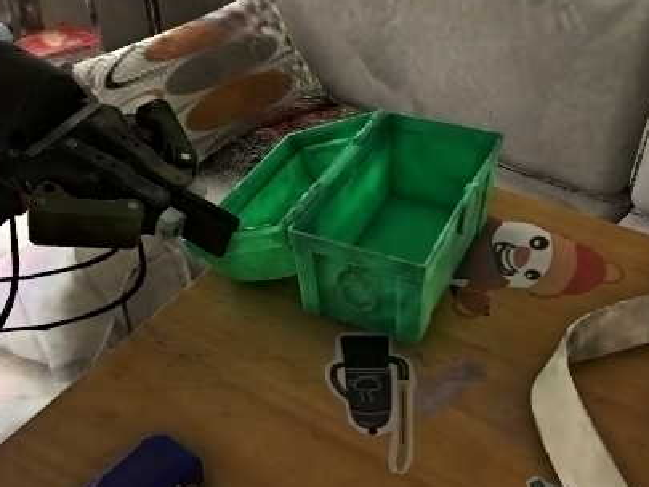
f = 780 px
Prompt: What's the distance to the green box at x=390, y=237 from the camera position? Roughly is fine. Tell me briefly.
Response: 19 inches from the camera.

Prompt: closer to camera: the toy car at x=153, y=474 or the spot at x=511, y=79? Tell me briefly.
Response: The toy car at x=153, y=474.

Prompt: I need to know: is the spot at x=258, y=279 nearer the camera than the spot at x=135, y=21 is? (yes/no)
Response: yes

